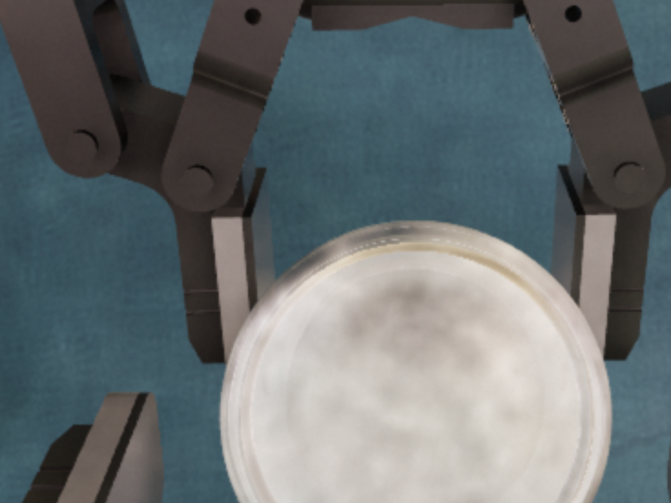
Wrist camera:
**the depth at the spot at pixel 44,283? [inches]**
12.7

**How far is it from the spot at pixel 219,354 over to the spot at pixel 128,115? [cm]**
4.7

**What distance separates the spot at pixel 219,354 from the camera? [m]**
0.187

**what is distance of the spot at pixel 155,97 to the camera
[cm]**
17.5

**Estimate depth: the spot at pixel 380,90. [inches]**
12.3

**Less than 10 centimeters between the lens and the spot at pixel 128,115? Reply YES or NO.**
NO

